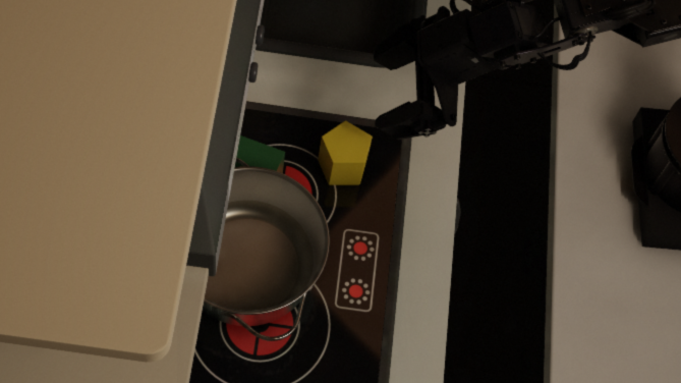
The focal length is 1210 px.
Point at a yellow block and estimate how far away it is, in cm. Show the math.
Pixel: (346, 157)
Edges: (335, 185), (350, 123)
Size in the image = sqrt((350 - 335)**2 + (185 - 123)**2) = 64 px
Real size ~ 5.3 cm
Depth = focal length * real size / size in the image = 1210 * 5.3 / 64 = 100.2 cm
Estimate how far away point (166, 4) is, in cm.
57.0
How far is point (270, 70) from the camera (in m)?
1.031
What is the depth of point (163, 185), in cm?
52.4
